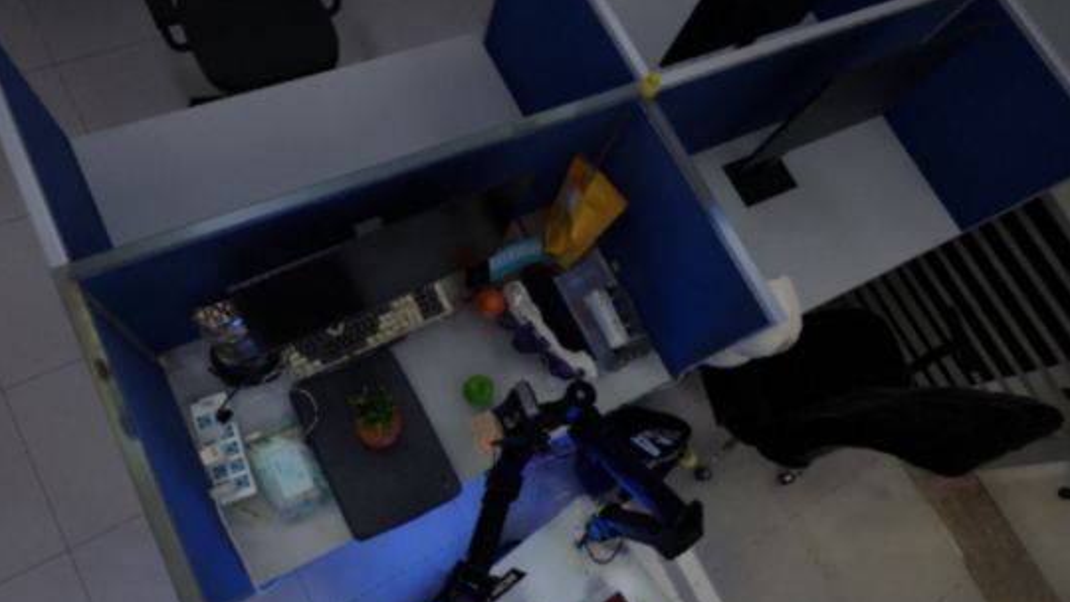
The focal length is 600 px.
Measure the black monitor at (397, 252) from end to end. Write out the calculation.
Actual size ≈ 61.1 cm
Endpoints: (241, 320), (523, 198)
Size in pixels = √((523 − 241)² + (320 − 198)²) = 307 px
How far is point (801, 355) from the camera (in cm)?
210.3
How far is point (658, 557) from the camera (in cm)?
229.9
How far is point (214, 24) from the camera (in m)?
2.005
